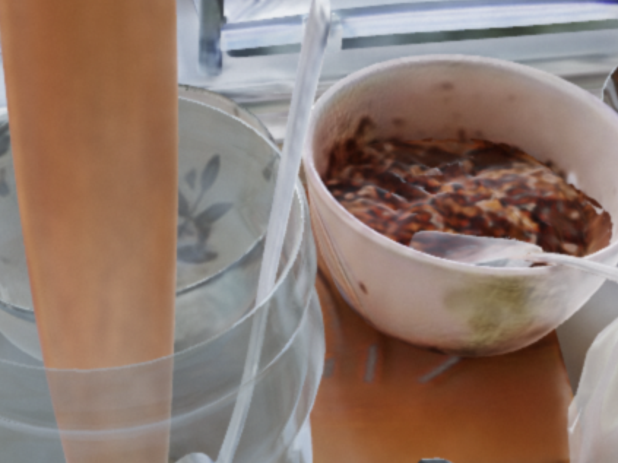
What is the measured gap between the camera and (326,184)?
0.377 m

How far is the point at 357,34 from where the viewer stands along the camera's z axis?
0.420 metres

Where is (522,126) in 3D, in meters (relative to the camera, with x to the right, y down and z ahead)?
(0.077, -0.038, 0.398)

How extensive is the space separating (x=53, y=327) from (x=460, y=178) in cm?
20.8

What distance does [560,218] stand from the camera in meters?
0.375

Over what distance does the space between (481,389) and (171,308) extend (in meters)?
0.163

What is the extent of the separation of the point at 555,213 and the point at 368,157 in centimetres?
6.8

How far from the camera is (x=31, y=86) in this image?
0.183 meters

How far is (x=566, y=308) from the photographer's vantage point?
1.110ft

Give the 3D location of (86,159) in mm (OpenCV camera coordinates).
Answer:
(-41, -13, 188)

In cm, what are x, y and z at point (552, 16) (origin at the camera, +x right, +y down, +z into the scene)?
(9.6, -8.5, 43.5)

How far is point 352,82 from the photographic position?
14.87 inches

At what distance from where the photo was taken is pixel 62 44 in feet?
0.584

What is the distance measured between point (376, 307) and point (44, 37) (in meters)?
0.189

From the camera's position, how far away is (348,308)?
0.373 m

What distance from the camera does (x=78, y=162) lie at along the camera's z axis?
188mm
